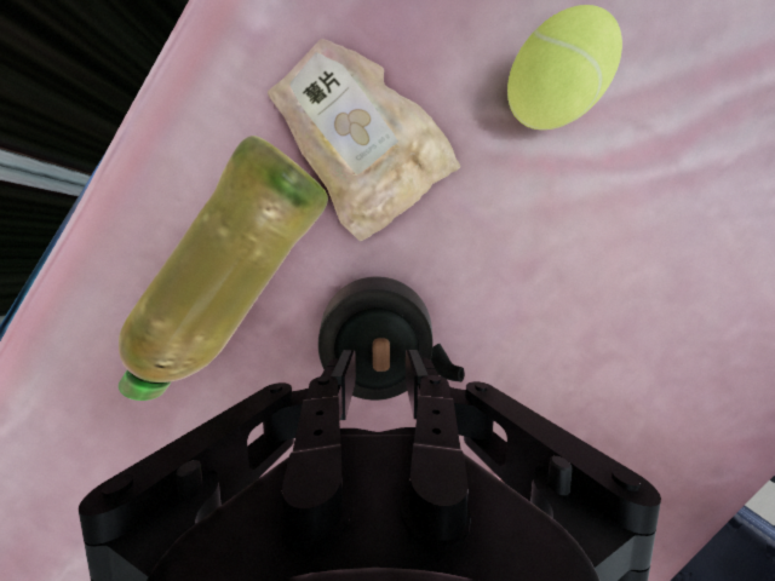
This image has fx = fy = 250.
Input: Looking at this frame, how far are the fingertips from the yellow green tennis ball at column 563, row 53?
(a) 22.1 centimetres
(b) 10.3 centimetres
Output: (a) 22.1 centimetres
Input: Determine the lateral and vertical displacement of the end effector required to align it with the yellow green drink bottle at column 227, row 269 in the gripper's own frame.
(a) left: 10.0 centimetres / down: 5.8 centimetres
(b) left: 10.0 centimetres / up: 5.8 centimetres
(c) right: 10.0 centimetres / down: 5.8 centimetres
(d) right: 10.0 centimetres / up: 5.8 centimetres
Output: (b) left: 10.0 centimetres / up: 5.8 centimetres
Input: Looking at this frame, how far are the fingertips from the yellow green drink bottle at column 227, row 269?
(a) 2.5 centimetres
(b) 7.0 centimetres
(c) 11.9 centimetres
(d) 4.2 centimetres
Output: (c) 11.9 centimetres
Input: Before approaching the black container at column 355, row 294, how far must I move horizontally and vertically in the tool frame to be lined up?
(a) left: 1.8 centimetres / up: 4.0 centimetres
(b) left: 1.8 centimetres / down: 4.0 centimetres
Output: (a) left: 1.8 centimetres / up: 4.0 centimetres
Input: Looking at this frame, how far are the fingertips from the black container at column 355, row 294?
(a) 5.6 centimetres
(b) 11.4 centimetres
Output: (a) 5.6 centimetres
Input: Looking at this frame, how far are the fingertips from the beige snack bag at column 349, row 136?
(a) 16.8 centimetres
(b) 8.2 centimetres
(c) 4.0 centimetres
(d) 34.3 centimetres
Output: (a) 16.8 centimetres
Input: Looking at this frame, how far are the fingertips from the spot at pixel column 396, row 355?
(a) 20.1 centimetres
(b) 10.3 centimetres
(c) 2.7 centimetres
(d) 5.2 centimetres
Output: (c) 2.7 centimetres
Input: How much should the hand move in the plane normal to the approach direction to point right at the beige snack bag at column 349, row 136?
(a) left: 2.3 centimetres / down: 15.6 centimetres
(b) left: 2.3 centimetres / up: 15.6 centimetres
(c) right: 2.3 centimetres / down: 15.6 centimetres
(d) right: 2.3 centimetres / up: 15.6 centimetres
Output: (b) left: 2.3 centimetres / up: 15.6 centimetres
